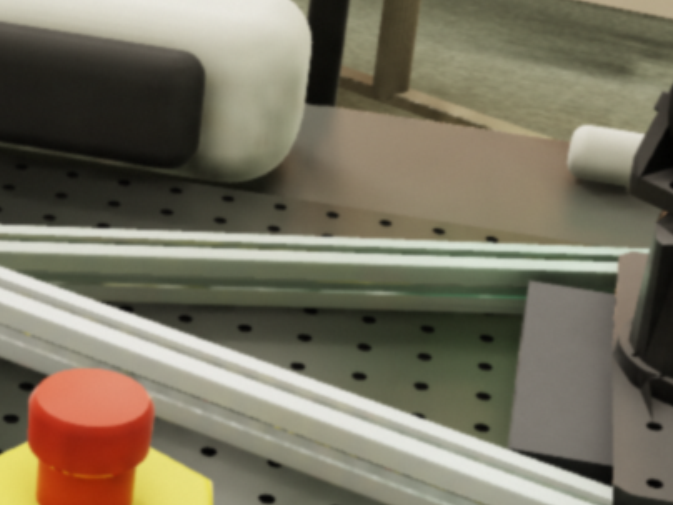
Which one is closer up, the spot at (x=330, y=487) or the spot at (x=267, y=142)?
spot at (x=330, y=487)
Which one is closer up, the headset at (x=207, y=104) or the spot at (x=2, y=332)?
spot at (x=2, y=332)
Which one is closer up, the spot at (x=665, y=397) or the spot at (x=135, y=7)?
spot at (x=665, y=397)
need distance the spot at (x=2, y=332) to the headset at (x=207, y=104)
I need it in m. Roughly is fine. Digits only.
0.20
